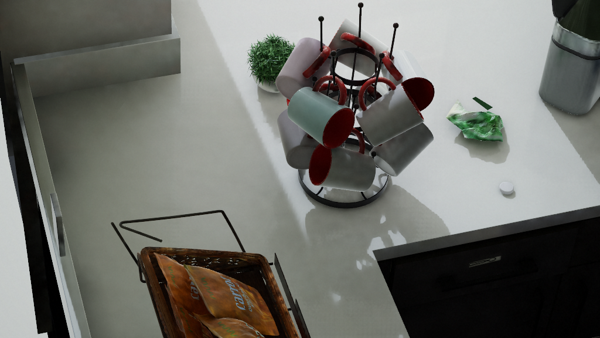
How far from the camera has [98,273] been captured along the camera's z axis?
2895mm

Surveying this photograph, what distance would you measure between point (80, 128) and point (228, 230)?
0.427m

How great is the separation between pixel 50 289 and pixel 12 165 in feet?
2.160

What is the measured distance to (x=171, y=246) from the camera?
2951 millimetres

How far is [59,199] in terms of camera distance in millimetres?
3020

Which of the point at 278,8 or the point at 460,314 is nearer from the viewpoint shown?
the point at 460,314

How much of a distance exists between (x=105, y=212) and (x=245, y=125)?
0.381m

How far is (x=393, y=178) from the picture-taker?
10.195ft

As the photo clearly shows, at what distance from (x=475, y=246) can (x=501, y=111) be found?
367 millimetres

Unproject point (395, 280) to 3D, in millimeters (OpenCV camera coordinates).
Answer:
(198, 231, 3045)

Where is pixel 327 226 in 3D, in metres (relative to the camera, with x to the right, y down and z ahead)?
(0.056, 0.118, 3.007)

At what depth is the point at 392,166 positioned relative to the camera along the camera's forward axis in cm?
294.0

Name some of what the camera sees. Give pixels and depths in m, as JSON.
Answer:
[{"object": "green crumpled wrapper", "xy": [479, 129], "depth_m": 3.168}, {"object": "hanging mug", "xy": [334, 122], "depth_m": 2.894}, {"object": "black mug tree", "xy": [359, 83], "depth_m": 2.849}, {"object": "potted plant", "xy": [263, 72], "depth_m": 3.200}, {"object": "orange chip bags", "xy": [230, 303], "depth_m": 2.333}]

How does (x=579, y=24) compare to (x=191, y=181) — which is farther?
(x=579, y=24)

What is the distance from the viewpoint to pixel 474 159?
3.158 metres

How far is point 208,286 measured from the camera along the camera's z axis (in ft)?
7.672

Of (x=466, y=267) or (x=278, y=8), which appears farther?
(x=278, y=8)

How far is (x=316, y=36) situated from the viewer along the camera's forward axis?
3.402 metres
